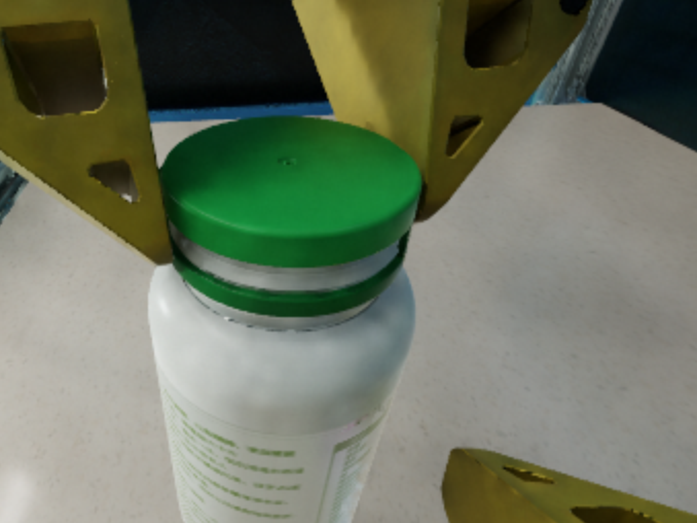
Query: Of the white pill bottle at 284,229 and the spot at pixel 543,258, which lies nearer to the camera?
(A) the spot at pixel 543,258 (B) the white pill bottle at 284,229
Result: (B) the white pill bottle at 284,229
Query: What's the camera depth reading for the spot at pixel 188,342?
(A) 0.068 meters (B) 0.016 meters (C) 0.008 meters (D) 0.033 meters
Result: (A) 0.068 meters
Query: Am I right that the spot at pixel 112,340 is closer to the camera than the spot at pixel 541,200, or not?
(A) Yes (B) No
Result: (A) Yes
Query: Is the spot at pixel 667,419 or the spot at pixel 469,274 the nearer one?
(A) the spot at pixel 667,419 (B) the spot at pixel 469,274
Result: (A) the spot at pixel 667,419
Query: If you measured straight from the spot at pixel 667,419 to the white pill bottle at 284,229 with a ruler, what would you get?
(A) 0.532 meters (B) 0.311 meters
Result: (B) 0.311 meters
Query: Determine the distance from the spot at pixel 140,44 to the spot at pixel 112,340.
(A) 0.288 meters (B) 0.176 meters (C) 0.471 meters
Result: (C) 0.471 meters
Query: What's the 3D distance the spot at pixel 543,258 to the spot at pixel 541,200?
(A) 0.093 meters (B) 0.046 meters
Result: (A) 0.093 meters
